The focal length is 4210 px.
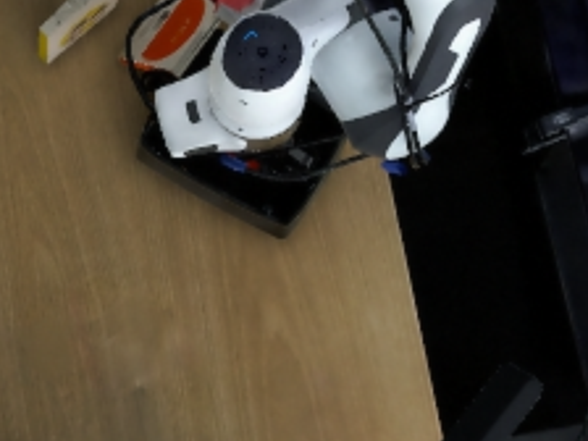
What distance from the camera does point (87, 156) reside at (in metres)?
4.00

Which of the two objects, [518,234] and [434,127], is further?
[518,234]

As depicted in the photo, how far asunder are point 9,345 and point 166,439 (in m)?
0.17

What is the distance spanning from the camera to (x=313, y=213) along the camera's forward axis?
3997mm

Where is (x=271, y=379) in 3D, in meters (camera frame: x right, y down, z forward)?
(-0.021, 0.149, 3.960)

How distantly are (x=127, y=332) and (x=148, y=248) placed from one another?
0.273ft

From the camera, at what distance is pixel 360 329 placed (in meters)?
3.98

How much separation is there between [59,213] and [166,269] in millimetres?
114

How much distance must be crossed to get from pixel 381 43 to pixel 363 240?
0.44 metres

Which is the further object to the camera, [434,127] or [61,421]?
[61,421]

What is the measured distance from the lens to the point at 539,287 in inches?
186.81

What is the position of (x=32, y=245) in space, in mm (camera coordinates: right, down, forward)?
(-246, 23, 3973)

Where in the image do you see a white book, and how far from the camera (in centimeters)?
[74,22], 394.7 centimeters

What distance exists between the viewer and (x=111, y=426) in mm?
3941

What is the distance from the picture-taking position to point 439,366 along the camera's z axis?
471.8 cm

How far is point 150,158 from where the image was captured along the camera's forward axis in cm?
395.1

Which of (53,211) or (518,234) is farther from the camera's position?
(518,234)

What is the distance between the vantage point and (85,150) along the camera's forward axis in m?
4.00
